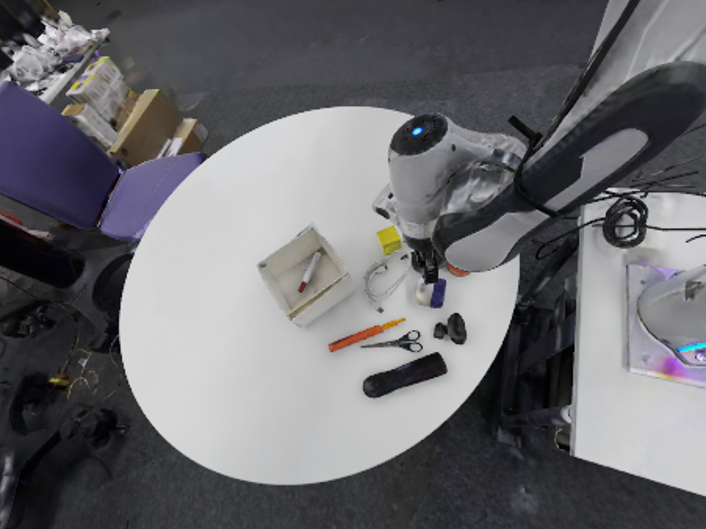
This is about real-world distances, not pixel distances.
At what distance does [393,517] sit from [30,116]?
2.197 meters

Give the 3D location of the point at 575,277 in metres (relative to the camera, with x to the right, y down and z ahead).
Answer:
(0.813, 0.056, 1.168)

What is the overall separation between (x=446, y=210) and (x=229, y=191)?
908mm

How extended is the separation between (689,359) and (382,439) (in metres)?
0.568

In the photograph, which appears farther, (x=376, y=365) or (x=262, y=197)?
(x=262, y=197)

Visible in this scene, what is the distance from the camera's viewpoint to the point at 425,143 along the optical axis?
1.235ft

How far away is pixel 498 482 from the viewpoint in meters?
1.100

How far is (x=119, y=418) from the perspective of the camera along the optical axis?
1.511 metres

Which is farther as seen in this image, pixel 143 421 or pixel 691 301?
pixel 143 421

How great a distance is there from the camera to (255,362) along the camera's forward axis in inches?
29.91

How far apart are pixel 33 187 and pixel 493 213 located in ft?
5.789

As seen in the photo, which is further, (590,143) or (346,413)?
(346,413)

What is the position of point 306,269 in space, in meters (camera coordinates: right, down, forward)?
(-0.138, 0.019, 0.858)

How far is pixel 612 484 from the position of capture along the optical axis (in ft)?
3.426

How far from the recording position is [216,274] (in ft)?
3.015

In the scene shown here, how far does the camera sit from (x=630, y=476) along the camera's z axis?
1047 mm

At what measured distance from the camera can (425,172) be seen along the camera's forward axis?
395 millimetres

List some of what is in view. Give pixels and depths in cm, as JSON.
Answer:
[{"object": "purple chair", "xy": [35, 161], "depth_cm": 126.2}, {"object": "white open box", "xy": [309, 305], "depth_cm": 72.2}]
